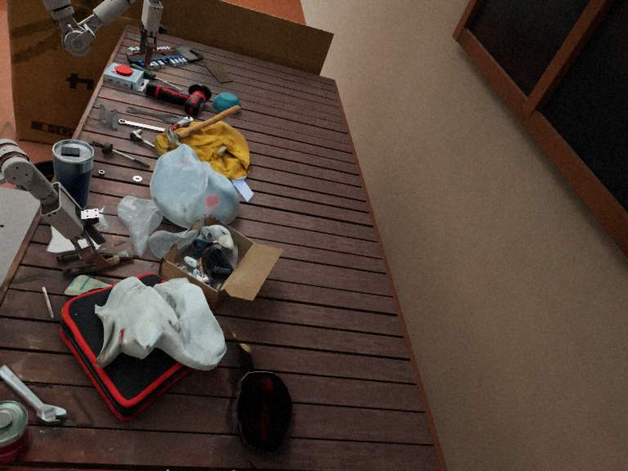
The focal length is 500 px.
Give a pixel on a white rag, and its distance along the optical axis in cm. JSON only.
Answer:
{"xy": [172, 327], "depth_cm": 92.7}

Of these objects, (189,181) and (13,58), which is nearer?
(189,181)

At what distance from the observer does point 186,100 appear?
1.757 meters

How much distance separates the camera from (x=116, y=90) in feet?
5.681

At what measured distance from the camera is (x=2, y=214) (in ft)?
5.251

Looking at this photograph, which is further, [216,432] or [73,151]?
[73,151]

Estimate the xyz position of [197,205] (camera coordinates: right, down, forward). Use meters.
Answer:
(-0.292, -0.075, 1.259)

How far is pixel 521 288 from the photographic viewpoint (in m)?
1.443

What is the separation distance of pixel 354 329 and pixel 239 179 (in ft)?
1.988

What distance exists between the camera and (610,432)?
3.604ft

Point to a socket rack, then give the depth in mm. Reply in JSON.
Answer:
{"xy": [172, 53], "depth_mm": 2027}

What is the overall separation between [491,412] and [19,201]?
5.373ft

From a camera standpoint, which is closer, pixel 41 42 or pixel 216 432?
pixel 216 432

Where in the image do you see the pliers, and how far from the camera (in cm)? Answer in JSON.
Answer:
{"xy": [124, 257], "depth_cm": 118.1}

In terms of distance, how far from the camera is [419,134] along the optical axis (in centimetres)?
223.6

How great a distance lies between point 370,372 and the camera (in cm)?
117.9

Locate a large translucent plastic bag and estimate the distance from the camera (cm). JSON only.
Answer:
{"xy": [181, 184], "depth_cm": 125.3}

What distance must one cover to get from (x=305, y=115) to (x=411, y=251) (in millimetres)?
716

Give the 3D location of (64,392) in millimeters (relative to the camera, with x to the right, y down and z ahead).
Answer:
(-461, 289, 925)

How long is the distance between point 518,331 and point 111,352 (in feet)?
3.552

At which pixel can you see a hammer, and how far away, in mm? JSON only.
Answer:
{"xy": [215, 119], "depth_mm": 1595}

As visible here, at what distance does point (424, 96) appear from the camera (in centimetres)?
224.5

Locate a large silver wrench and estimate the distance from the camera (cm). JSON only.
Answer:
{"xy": [49, 419], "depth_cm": 87.3}
